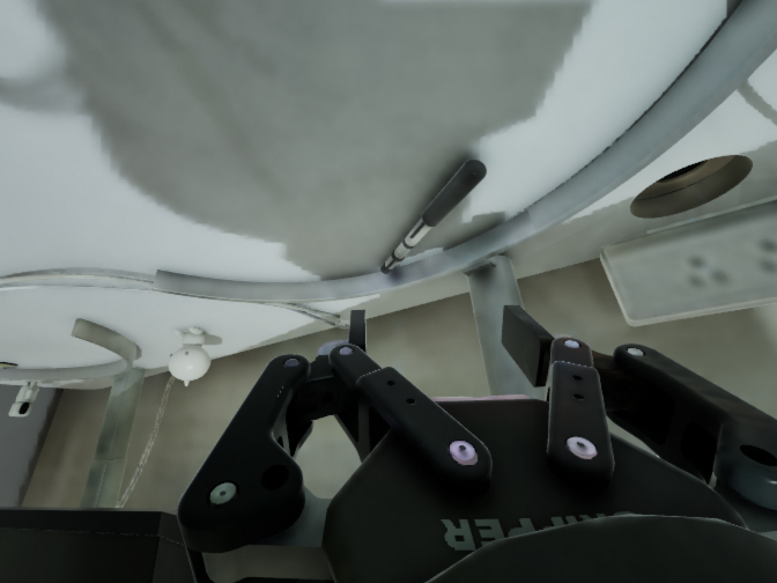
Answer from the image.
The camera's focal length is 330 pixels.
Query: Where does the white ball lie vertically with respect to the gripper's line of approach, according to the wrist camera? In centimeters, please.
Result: down by 14.7
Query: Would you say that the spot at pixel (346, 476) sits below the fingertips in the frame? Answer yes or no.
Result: Yes
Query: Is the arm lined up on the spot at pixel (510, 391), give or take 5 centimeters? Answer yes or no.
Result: No
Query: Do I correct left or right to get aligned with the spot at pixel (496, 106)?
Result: right
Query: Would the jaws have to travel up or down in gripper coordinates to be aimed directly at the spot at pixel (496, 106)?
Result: up
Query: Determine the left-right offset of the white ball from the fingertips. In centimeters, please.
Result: left by 25.7
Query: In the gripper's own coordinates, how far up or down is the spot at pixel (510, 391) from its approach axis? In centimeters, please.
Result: down by 7.9
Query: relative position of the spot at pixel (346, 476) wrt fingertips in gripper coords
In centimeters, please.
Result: left by 6.0 / down by 27.7 / forward by 15.6
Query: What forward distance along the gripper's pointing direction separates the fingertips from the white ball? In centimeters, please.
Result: 20.6
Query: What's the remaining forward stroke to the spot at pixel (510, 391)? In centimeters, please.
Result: 4.7
